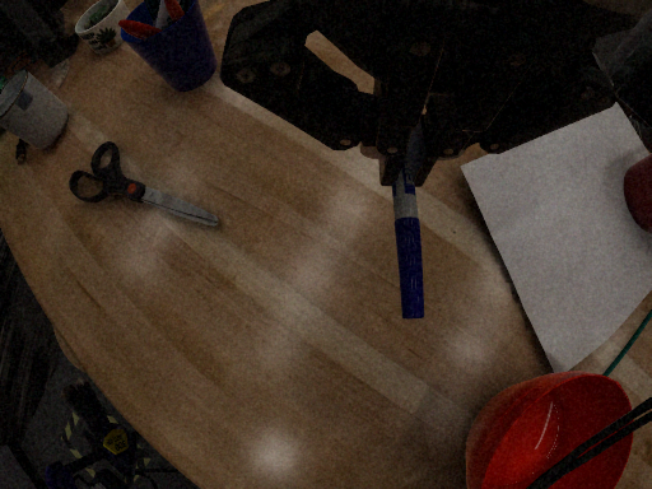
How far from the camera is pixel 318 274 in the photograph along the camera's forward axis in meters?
0.26

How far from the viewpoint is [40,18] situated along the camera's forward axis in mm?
268

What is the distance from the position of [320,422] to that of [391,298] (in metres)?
0.12

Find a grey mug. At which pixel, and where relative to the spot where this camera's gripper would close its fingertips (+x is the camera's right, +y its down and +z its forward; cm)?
(23,112), offset (-38.8, -11.4, 7.7)

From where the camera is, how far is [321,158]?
281mm

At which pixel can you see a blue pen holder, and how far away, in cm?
(185, 70), 27.5 cm

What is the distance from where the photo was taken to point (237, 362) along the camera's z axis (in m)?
0.25

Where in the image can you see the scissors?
(192,213)

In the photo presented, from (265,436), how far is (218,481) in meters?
0.07

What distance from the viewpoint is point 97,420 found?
366 mm

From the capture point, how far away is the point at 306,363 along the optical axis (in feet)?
0.81

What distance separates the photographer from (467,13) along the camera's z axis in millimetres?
57

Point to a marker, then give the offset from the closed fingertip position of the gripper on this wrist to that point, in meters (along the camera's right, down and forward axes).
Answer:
(405, 205), offset (-0.001, 0.020, -0.016)

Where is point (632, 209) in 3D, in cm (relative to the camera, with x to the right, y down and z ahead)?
(32.8, -3.7, 24.2)

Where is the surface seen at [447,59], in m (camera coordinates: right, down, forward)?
(0.032, -0.049, 0.074)

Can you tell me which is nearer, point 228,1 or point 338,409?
point 338,409

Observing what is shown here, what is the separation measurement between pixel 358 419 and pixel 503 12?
26.3cm

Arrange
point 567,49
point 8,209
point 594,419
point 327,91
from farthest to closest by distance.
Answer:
point 8,209
point 594,419
point 327,91
point 567,49

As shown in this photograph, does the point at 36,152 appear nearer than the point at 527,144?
No

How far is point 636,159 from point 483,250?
0.26 metres

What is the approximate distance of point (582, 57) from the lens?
0.07 metres
